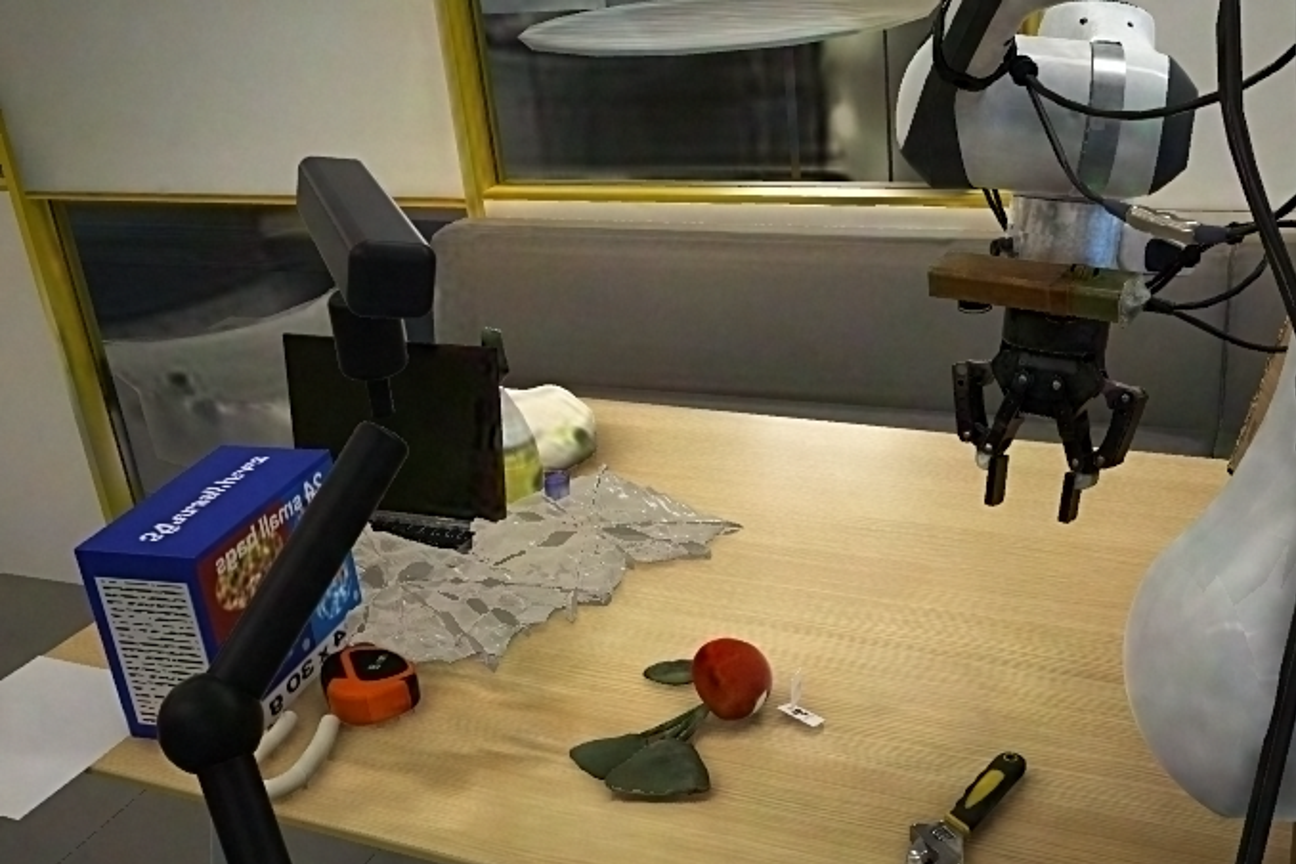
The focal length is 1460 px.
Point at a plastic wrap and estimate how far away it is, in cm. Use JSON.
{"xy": [610, 513], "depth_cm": 166.2}
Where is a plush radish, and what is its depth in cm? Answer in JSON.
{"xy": [626, 763], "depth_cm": 124.6}
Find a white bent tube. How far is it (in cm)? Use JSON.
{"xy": [322, 738], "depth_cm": 130.3}
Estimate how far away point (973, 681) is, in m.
1.339
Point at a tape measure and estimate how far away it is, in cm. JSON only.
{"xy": [383, 683], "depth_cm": 134.7}
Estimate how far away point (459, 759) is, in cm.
129.0
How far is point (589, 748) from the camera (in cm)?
127.9
